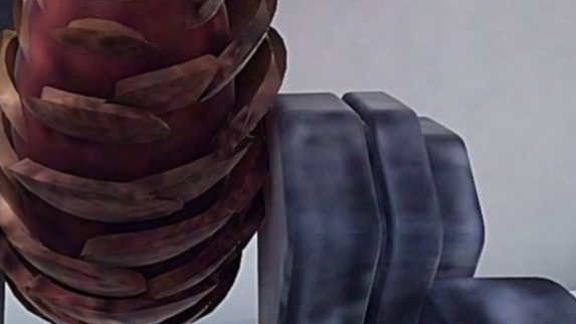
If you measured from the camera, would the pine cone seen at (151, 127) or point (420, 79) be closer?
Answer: pine cone seen at (151, 127)
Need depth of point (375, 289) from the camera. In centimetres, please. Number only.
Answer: 9.5
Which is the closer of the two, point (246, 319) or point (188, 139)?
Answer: point (188, 139)
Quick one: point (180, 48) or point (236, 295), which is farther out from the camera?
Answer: point (236, 295)
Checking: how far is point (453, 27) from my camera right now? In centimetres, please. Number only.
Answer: 22.1
